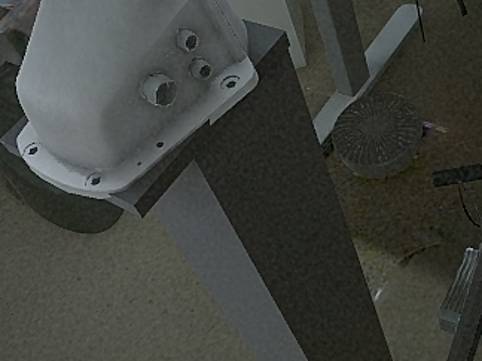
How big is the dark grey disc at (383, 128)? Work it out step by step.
True span ~ 21.3 cm
Edges: (346, 166), (410, 102)
Apparent span = sqrt((410 - 346)**2 + (166 - 102)**2) = 91 px
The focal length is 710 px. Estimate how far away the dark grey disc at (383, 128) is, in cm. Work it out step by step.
Depth = focal length * true span / apparent span = 710 * 21.3 / 91 = 166.2 cm
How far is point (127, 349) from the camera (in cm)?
151.8
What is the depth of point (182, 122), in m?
0.56
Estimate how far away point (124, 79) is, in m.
0.52
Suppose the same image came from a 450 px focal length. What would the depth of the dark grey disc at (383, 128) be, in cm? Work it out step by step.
Depth = focal length * true span / apparent span = 450 * 21.3 / 91 = 105.3 cm
